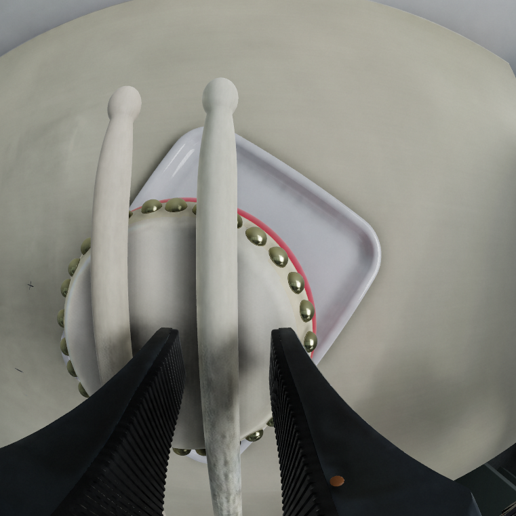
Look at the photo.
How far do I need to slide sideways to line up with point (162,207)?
left 29 millimetres
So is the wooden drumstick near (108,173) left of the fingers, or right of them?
left
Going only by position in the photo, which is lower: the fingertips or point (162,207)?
the fingertips
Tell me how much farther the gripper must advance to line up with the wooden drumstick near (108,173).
24 millimetres
